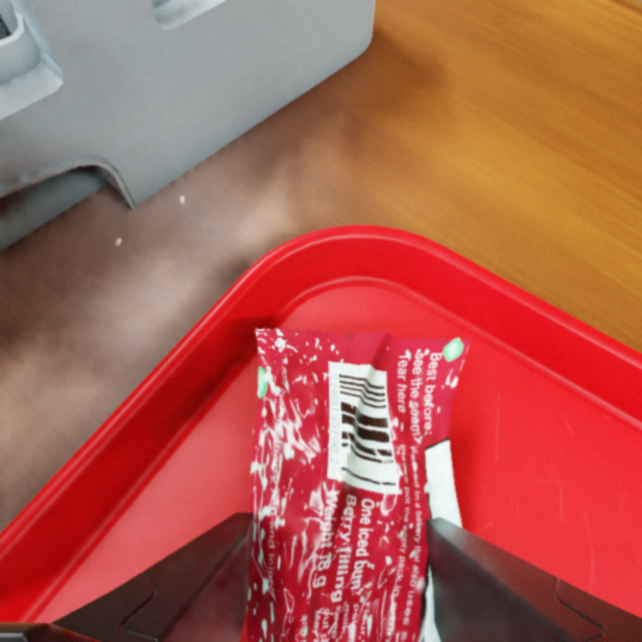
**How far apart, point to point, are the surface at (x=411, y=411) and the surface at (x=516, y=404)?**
55 mm

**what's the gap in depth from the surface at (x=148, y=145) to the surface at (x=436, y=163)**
31 mm

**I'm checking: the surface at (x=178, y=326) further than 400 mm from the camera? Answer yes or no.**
no

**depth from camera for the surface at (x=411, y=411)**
112 mm

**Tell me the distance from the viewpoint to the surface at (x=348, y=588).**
91 mm

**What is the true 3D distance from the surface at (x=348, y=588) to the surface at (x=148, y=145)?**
161 mm

